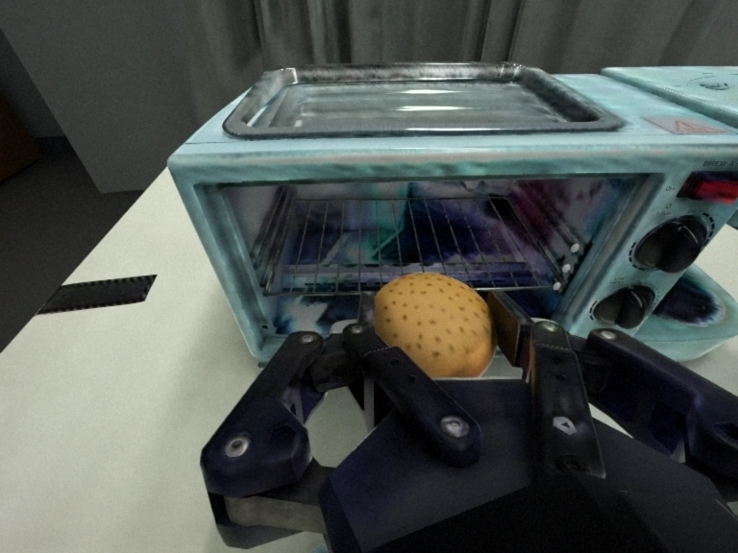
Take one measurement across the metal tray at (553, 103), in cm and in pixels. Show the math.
Real span ≈ 23.1 cm
Edge pixels: (240, 101), (584, 95)
Span in the image = sqrt((584 - 240)^2 + (101 - 95)^2) = 344 px
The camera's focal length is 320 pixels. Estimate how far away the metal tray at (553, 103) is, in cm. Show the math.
Distance from the camera = focal length * real span / span in the image = 320 * 23.1 / 344 = 21.5 cm
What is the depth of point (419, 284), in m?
0.165
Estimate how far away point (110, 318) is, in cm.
35.2
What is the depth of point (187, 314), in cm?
35.5
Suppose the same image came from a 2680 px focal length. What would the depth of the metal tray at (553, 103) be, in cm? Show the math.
Distance from the camera = focal length * real span / span in the image = 2680 * 23.1 / 344 = 180.0 cm
